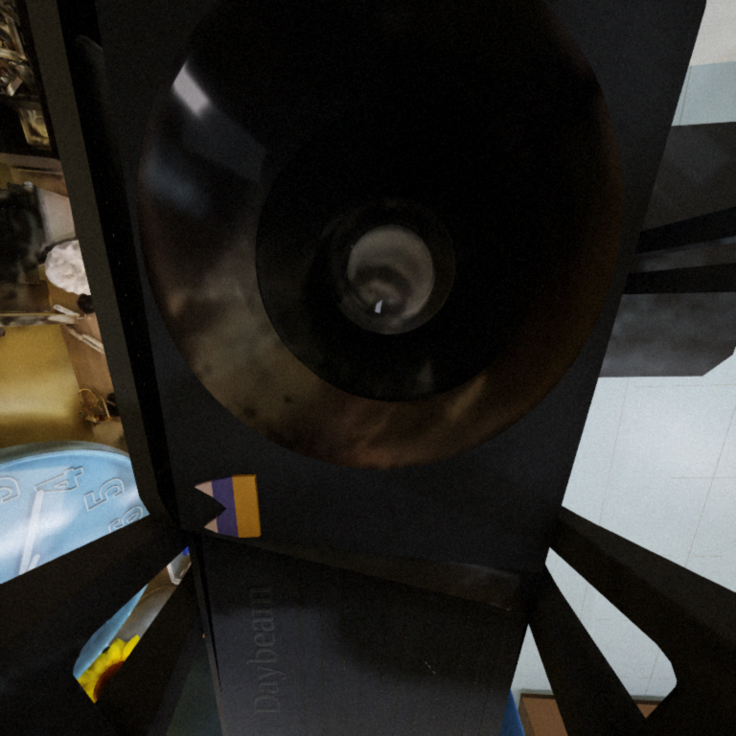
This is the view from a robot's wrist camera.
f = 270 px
<question>What's the depth to the spot at (685, 190)?
[a] 641 millimeters [b] 357 millimeters</question>
<answer>a</answer>
<question>Report the depth value at the spot at (220, 641).
[a] 166 millimeters [b] 76 millimeters [c] 362 millimeters</question>
<answer>b</answer>
<question>For this image, determine the depth of the spot at (587, 723).
[a] 61 millimeters [b] 105 millimeters</question>
<answer>a</answer>
<question>Roughly how far is the spot at (587, 723) from the spot at (241, 315) in the actual scene?
[a] 63 millimeters [b] 471 millimeters [c] 123 millimeters [d] 240 millimeters</question>
<answer>c</answer>
<question>The spot at (475, 231) is how far from the camera?
[a] 136 millimeters [b] 71 millimeters</question>
<answer>b</answer>
<question>In this picture, how far from the camera is the spot at (316, 378)?
[a] 496 millimeters [b] 72 millimeters [c] 260 millimeters [d] 137 millimeters</question>
<answer>b</answer>
<question>Find the distance between the spot at (241, 315) and the camera.
[a] 39 millimeters [b] 61 millimeters</question>
<answer>b</answer>
<question>What distance is the spot at (674, 88) from the camera at?
[a] 96 millimeters [b] 46 millimeters</question>
<answer>b</answer>
